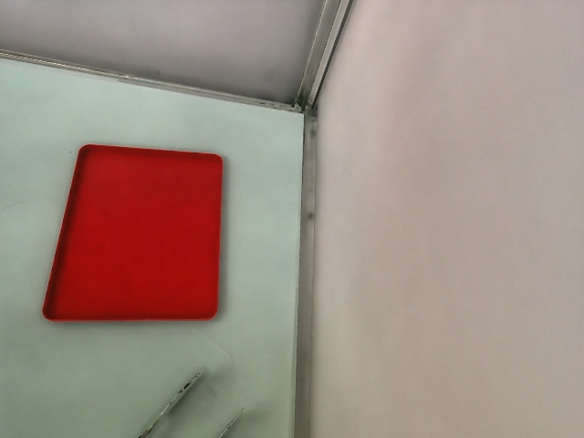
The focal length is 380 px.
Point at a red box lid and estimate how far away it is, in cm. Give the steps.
Position in the image: (130, 233)
Edge pixels: (60, 232), (219, 238)
Span in the image = sqrt((219 - 60)^2 + (238 - 232)^2) = 159 px
True span ≈ 20.4 cm
Depth = focal length * true span / span in the image = 380 * 20.4 / 159 = 48.8 cm
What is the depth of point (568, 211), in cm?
15.3
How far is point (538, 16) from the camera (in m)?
0.18
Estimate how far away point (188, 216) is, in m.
0.54
